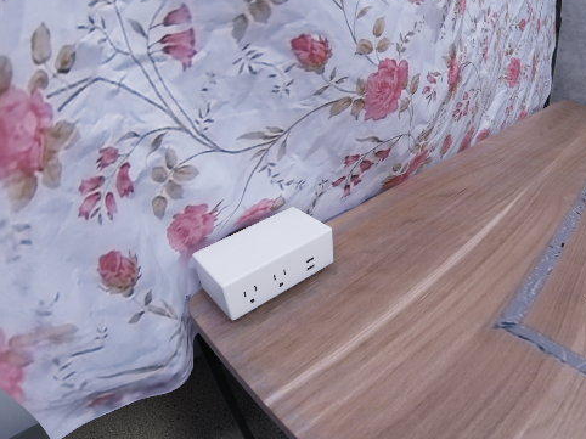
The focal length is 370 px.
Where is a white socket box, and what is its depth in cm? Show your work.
Pixel: (265, 257)
Opposite edges: (205, 290), (330, 228)
Apparent span = sqrt((330 - 205)**2 + (290 - 228)**2) = 140 px
Real span ~ 14.8 cm
Depth = focal length * real span / apparent span = 370 * 14.8 / 140 = 39.1 cm
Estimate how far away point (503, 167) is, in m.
0.645
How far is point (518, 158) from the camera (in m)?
0.681
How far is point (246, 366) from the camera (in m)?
0.308
